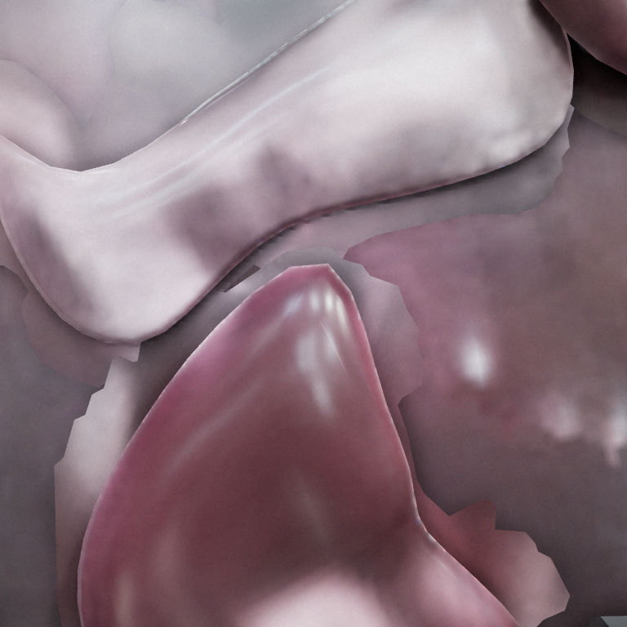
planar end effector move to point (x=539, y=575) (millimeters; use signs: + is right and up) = [+32, +8]
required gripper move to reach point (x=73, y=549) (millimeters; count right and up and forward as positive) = [-24, +12, +6]
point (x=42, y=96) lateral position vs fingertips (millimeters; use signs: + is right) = -26
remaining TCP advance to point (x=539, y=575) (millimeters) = 6
